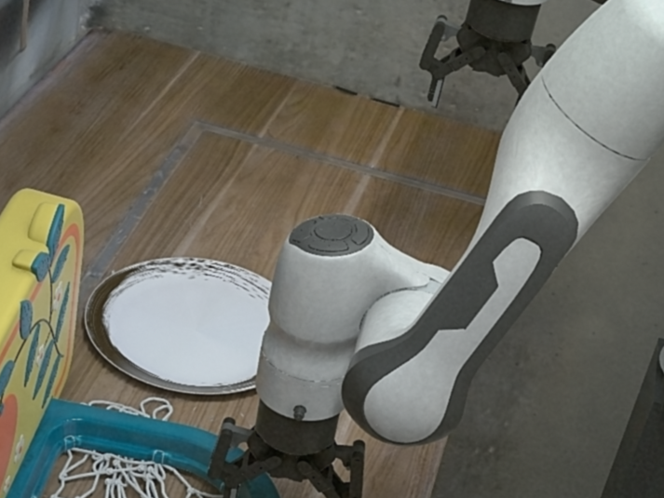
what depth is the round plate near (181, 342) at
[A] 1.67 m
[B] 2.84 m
[A]
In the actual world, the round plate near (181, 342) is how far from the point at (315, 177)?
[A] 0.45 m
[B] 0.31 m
[A]
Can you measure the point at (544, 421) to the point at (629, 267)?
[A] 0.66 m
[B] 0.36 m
[B]
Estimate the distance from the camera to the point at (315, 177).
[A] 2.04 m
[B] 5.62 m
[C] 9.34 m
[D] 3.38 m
[A]
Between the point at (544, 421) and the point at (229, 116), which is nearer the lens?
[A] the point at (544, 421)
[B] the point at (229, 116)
[B]
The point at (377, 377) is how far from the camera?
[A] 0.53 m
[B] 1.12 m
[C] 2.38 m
[B]
